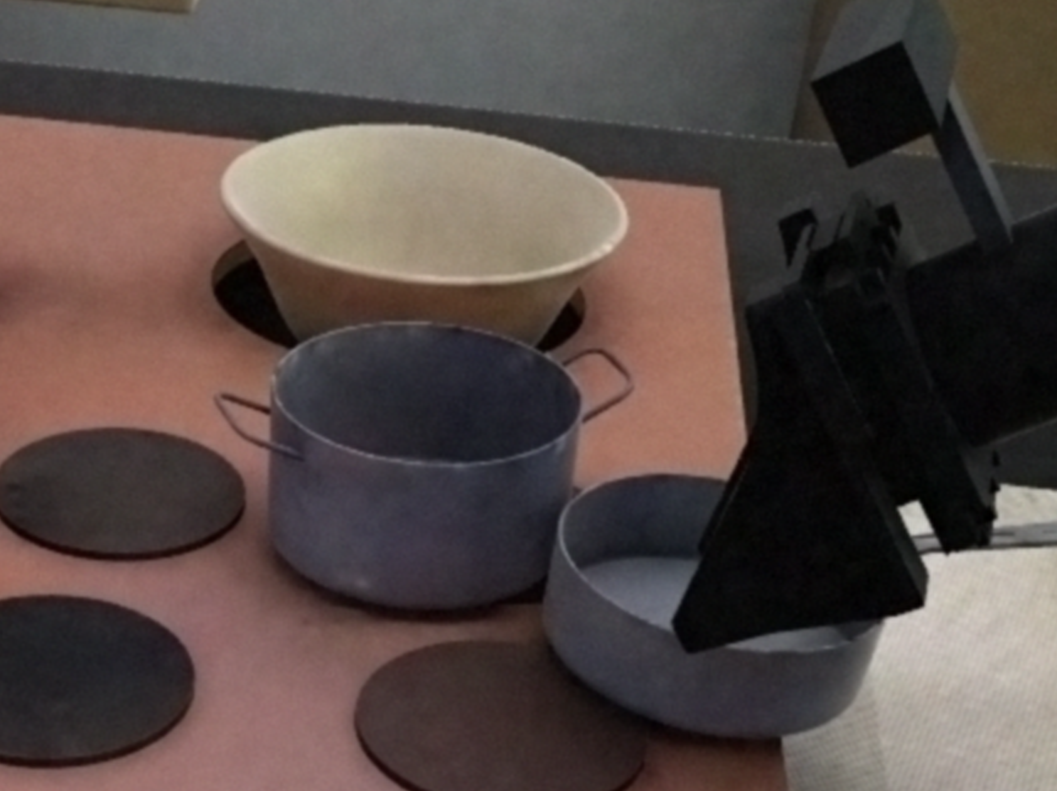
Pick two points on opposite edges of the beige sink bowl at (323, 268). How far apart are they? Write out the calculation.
Real size ≈ 17.0 cm
Edges: (238, 231), (621, 240)
Apparent size = √((621 − 238)² + (240 − 231)²) = 383 px
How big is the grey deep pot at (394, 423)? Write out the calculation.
Real size ≈ 12.0 cm
Edges: (243, 439), (572, 487)
Apparent size = √((572 − 243)² + (487 − 439)²) = 332 px
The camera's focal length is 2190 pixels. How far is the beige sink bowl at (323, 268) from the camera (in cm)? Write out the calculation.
Distance = focal length × real size / apparent size = 2190 × 17.0 / 383 = 97.2 cm
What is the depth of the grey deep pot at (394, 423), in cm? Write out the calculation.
Distance = focal length × real size / apparent size = 2190 × 12.0 / 332 = 79.2 cm
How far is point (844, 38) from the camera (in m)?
0.59
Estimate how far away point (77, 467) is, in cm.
85.5
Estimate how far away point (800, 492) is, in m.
0.63
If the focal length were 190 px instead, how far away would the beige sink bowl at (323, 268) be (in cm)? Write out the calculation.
Distance = focal length × real size / apparent size = 190 × 17.0 / 383 = 8.4 cm
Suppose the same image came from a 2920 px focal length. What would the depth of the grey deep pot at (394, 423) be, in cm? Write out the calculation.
Distance = focal length × real size / apparent size = 2920 × 12.0 / 332 = 105.5 cm
